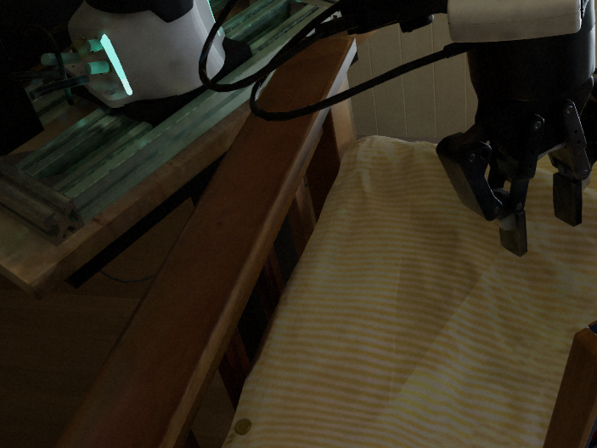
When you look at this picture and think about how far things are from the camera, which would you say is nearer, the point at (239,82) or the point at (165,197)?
The point at (239,82)
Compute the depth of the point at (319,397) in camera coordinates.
23.1 in
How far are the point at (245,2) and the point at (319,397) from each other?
27.5 in
